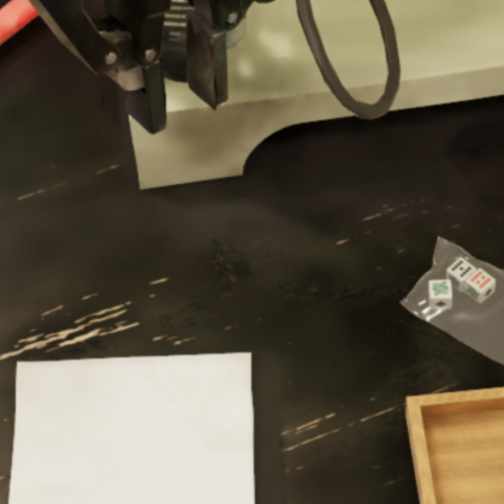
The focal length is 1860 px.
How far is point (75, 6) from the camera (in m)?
0.688
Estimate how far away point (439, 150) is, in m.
1.424
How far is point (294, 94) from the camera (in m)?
1.352
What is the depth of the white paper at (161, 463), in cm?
127.3
